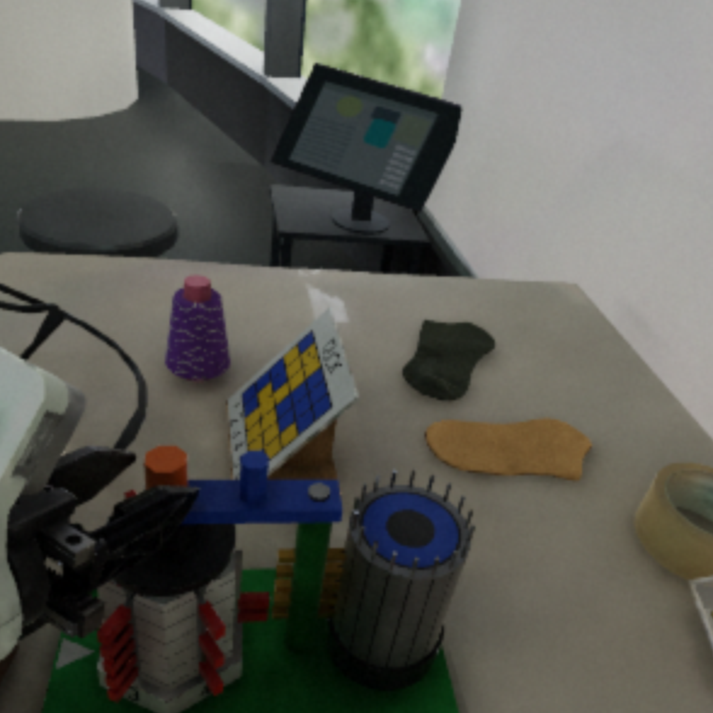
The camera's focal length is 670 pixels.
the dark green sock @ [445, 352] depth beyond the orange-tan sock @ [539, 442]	12 cm
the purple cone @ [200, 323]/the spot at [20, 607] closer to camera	the spot at [20, 607]
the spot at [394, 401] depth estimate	71 cm
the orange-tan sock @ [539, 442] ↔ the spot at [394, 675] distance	33 cm
